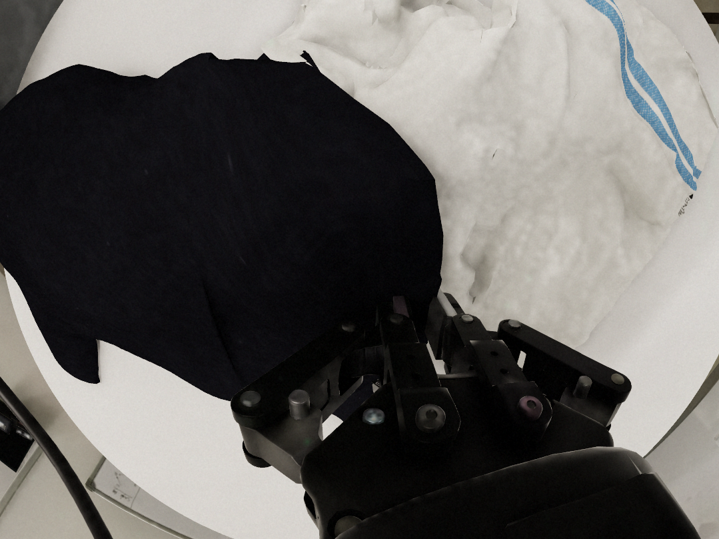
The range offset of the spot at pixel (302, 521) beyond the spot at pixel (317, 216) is 24.3 centimetres.
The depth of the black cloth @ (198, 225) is 12.0 centimetres.
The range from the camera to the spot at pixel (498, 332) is 12.1 centimetres.
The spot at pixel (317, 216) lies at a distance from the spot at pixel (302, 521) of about 43.2 centimetres.
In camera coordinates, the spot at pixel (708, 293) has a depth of 22.0 centimetres.
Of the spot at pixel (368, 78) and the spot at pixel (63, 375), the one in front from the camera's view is the spot at pixel (368, 78).
